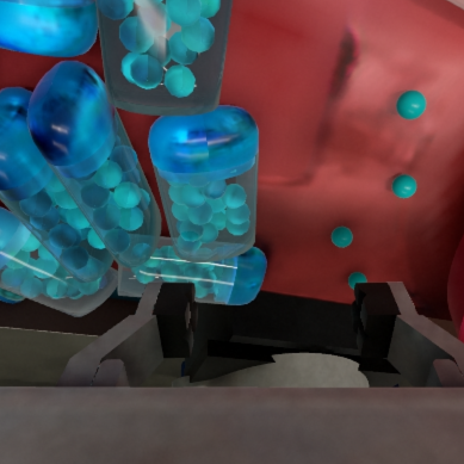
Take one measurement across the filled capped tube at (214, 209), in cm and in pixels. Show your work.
Real size: about 3.6 cm
Endpoints: (166, 215), (256, 204)
Apparent size = sqrt((256 - 166)^2 + (215 - 204)^2) = 91 px
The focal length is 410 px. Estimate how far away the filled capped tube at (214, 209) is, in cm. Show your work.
Distance = focal length * real size / apparent size = 410 * 3.6 / 91 = 16.2 cm
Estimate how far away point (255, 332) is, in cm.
29.1
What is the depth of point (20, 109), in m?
0.123
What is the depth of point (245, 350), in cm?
29.0
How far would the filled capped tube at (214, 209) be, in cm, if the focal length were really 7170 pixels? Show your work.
Distance = focal length * real size / apparent size = 7170 * 3.6 / 91 = 283.6 cm
